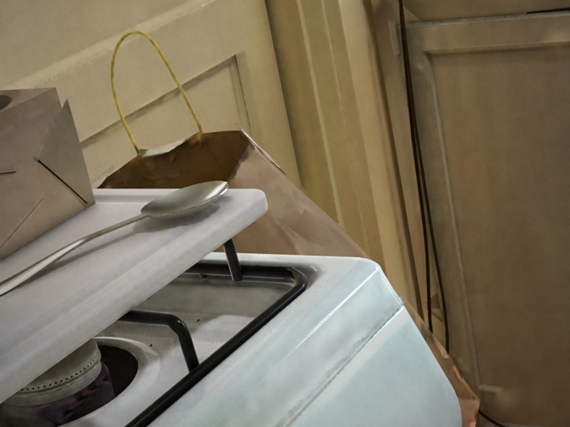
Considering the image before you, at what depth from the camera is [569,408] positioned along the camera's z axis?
204.0cm

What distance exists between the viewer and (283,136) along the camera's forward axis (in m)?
1.948

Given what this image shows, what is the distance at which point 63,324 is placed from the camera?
0.550 metres

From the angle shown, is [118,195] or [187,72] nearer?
[118,195]

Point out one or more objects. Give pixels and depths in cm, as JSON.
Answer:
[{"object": "metal spoon", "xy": [185, 202], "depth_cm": 68.2}]

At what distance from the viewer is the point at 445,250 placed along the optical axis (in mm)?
2024

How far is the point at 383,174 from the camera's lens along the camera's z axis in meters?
1.989

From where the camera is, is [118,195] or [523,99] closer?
[118,195]

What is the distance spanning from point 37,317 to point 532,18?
1364 mm

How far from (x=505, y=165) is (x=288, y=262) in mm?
1290

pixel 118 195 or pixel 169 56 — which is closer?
pixel 118 195

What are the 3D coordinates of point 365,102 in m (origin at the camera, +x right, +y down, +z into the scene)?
(0.132, -0.182, 1.924)

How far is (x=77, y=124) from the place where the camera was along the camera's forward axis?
151.0 cm

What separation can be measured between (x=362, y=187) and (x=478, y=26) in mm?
327

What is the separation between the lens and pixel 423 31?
188.4 centimetres

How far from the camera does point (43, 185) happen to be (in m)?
0.687

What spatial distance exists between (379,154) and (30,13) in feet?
2.369

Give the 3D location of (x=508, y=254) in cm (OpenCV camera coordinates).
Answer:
(37.6, 6.9, 197.8)
